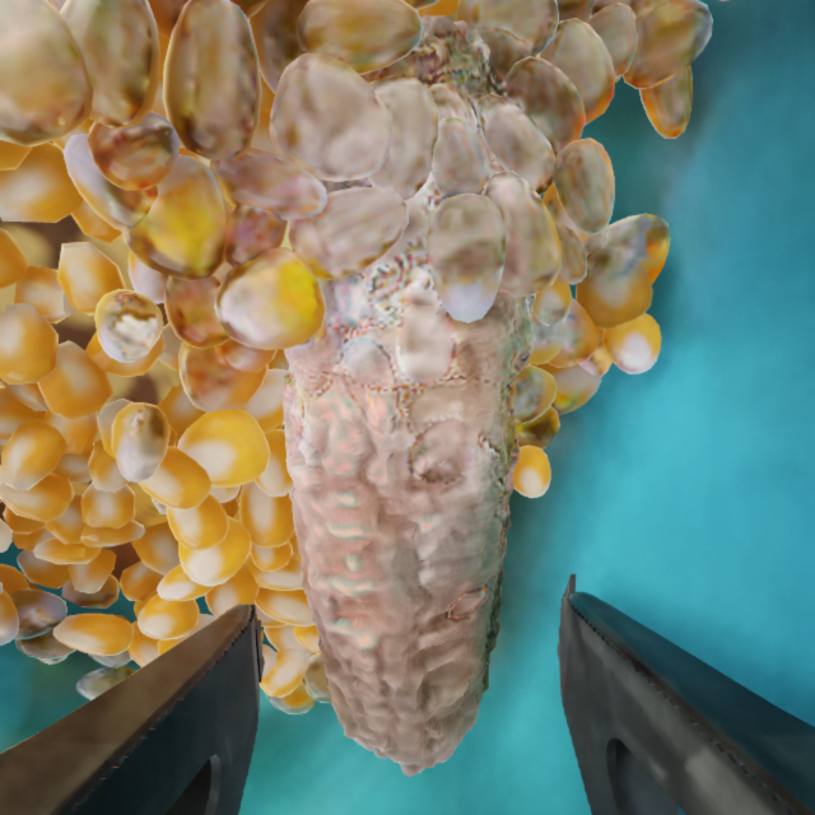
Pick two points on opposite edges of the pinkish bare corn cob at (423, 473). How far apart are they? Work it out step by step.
True size ≈ 3.1 cm
Endpoints: (286, 457), (514, 485)
Size in the image = sqrt((514 - 286)^2 + (485 - 457)^2) = 230 px
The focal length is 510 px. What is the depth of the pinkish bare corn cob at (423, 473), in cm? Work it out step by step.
Depth = focal length * true size / size in the image = 510 * 3.1 / 230 = 6.9 cm
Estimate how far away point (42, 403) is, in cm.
6.2
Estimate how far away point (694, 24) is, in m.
0.066
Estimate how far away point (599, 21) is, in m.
0.066
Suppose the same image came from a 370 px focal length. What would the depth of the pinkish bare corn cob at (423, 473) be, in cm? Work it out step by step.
Depth = focal length * true size / size in the image = 370 * 3.1 / 230 = 5.0 cm
